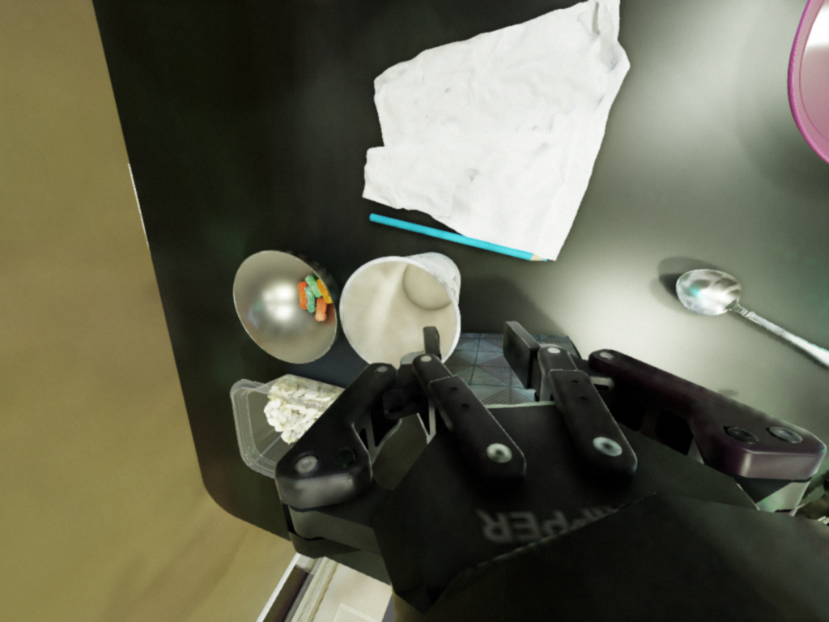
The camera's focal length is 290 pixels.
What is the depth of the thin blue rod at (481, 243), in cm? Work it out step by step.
Real size ≈ 17.5 cm
Edges: (370, 216), (547, 260)
Apparent size = √((547 - 370)² + (260 - 216)²) = 182 px
Depth = focal length · real size / apparent size = 290 · 17.5 / 182 = 27.9 cm
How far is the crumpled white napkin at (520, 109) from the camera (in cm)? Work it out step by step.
Real size ≈ 18.0 cm
Edges: (394, 65), (602, 139)
Apparent size = √((602 - 394)² + (139 - 65)²) = 221 px
Depth = focal length · real size / apparent size = 290 · 18.0 / 221 = 23.6 cm
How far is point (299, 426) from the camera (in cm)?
39.6
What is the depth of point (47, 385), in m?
0.337
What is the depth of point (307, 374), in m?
0.400
